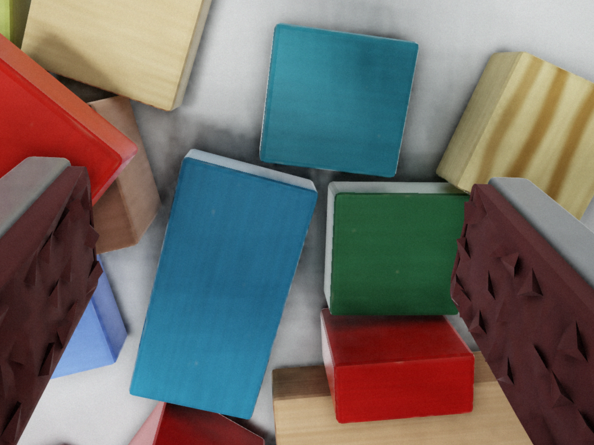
Prompt: If I drew a straight line from the teal square block @ x=353, y=105 to pixel x=76, y=198, how long would it be (centimetres)? Answer in JSON.
Response: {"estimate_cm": 6.6}

Prompt: How far is the teal square block @ x=353, y=105 from where the picture was taken (centimetres)? Answer in JSON.
Response: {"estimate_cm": 11.5}

Prompt: At what distance from the camera does pixel x=520, y=409 appear (centimetres)? Answer in JSON.
Response: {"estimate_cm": 5.6}

Prompt: pixel x=168, y=409 further from lens than pixel x=315, y=116
Answer in JSON.
Response: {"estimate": true}

Prompt: Give me the range from the camera to pixel x=355, y=127. Give it in centimetres. Answer in JSON.
Response: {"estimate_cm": 11.6}

Prompt: Quick check: how far is pixel x=168, y=409 from pixel x=214, y=299 (centimetres)? Answer in JSON.
Response: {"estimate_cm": 3.3}

Prompt: I'm wondering how far pixel x=355, y=127 is from pixel x=520, y=409. Give it in centimetres. Answer in JSON.
Response: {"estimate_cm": 7.2}

